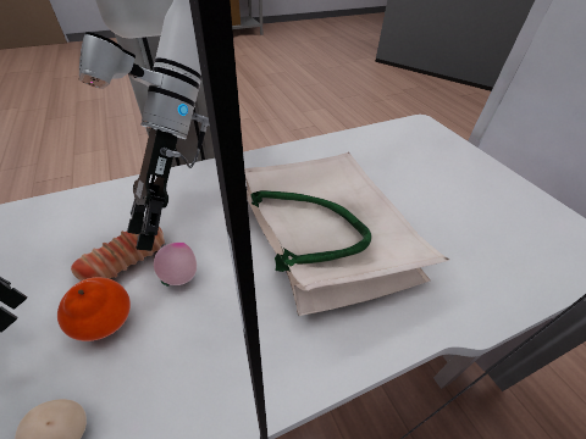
What is the depth value of the pink round toy at 171,272? (in cm) No need to be exact. around 47 cm
Between the red orange round fruit at 82,321 and the beige round food at 51,432, which is at greater depth? the red orange round fruit
Say which is more distant from the camera: the beige handbag at 322,239 or point 308,377. the beige handbag at 322,239
Distance to point 315,167 exceeds distance to point 101,267 by how much? (in cm) No need to be exact. around 17 cm
